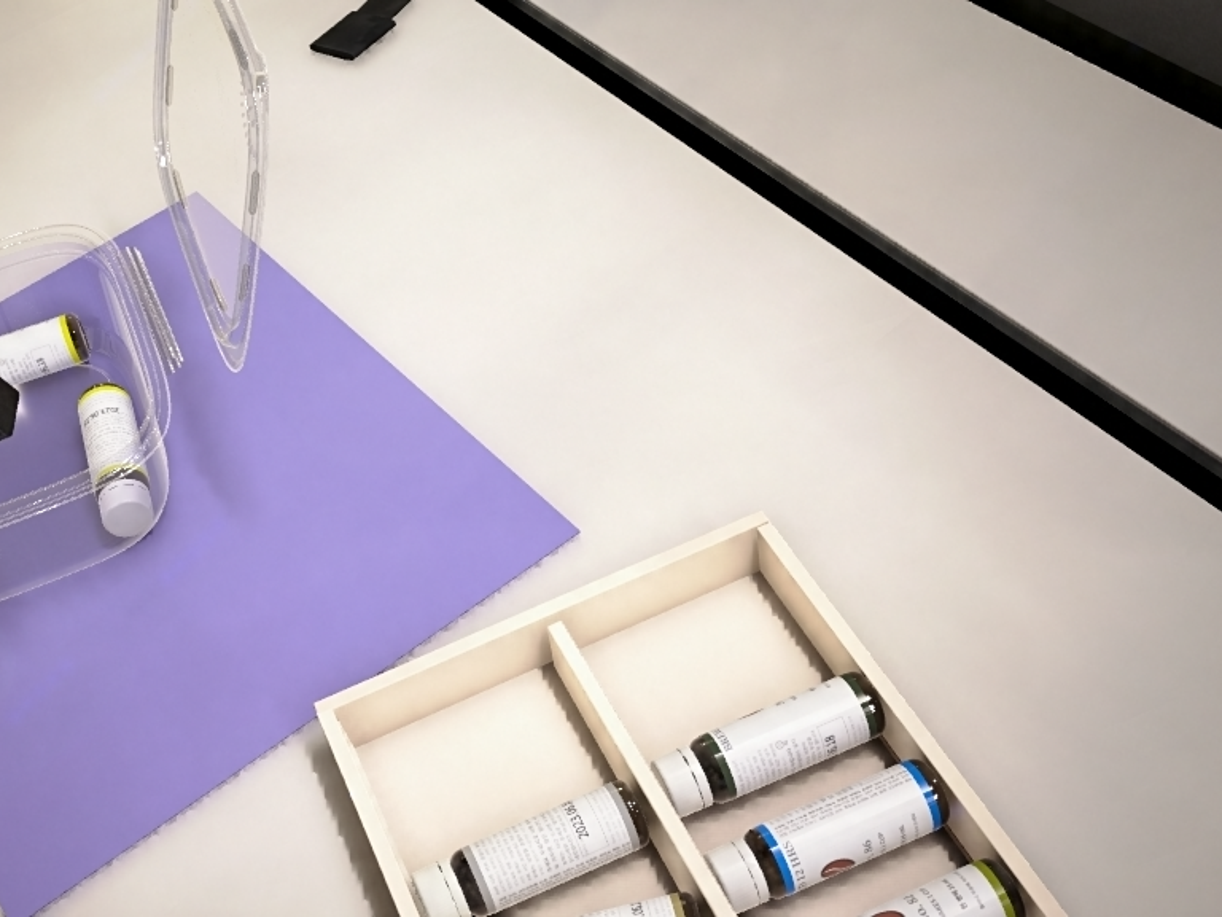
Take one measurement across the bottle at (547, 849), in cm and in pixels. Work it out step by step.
Real span ≈ 6.5 cm
Endpoints: (460, 888), (641, 808)
Span in the image = √((641 - 460)² + (888 - 808)²) = 198 px
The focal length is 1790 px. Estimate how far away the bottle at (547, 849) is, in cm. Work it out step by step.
Depth = focal length · real span / span in the image = 1790 · 6.5 / 198 = 58.8 cm
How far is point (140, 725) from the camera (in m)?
0.683
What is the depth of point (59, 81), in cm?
102.5
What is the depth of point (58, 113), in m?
1.002
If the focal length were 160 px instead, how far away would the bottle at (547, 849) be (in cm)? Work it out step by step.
Depth = focal length · real span / span in the image = 160 · 6.5 / 198 = 5.3 cm
